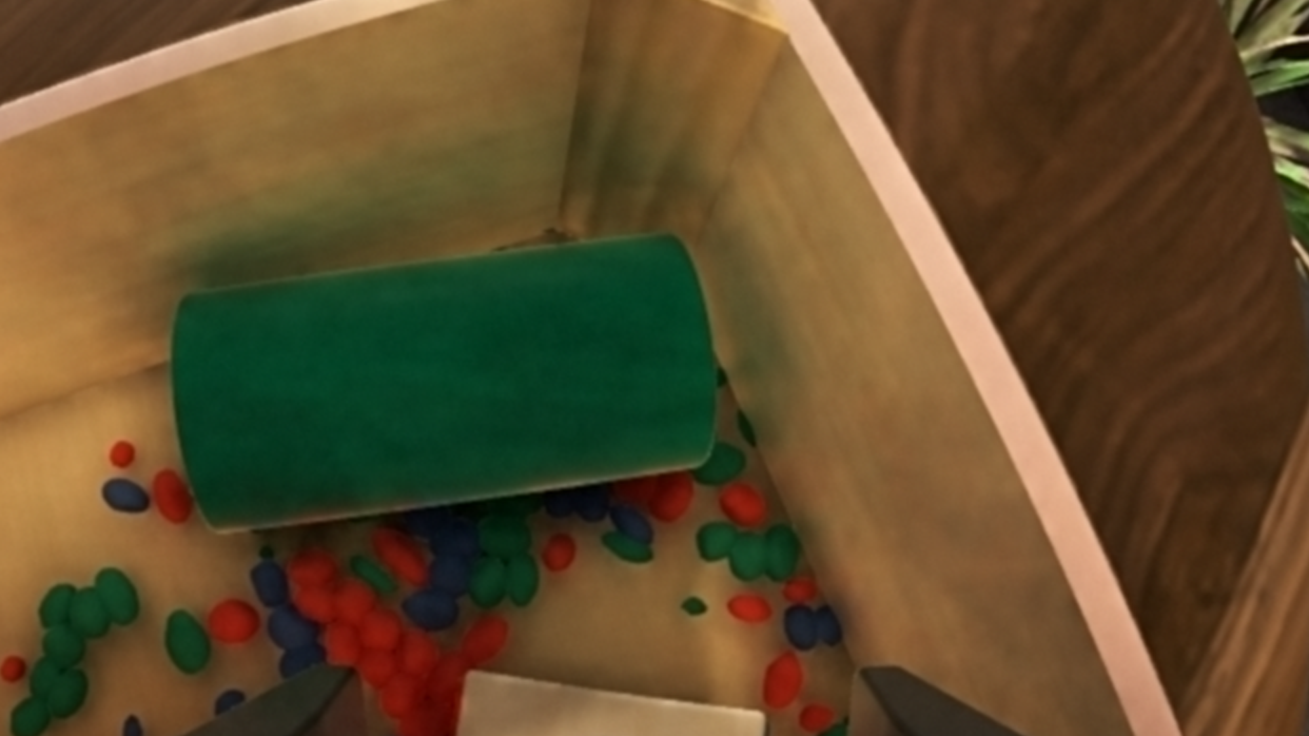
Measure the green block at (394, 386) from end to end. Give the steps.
Real size ≈ 5.8 cm
Opposite edges: (174, 416), (711, 344)
Size in the image = √((711 − 174)² + (416 − 344)²) = 542 px
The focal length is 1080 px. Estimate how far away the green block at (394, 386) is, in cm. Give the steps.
Distance = focal length × real size / size in the image = 1080 × 5.8 / 542 = 11.6 cm
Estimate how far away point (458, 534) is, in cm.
13.1
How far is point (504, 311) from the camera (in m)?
0.12
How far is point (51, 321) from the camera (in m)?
0.12
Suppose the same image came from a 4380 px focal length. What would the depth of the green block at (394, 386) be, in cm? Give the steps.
Distance = focal length × real size / size in the image = 4380 × 5.8 / 542 = 46.9 cm
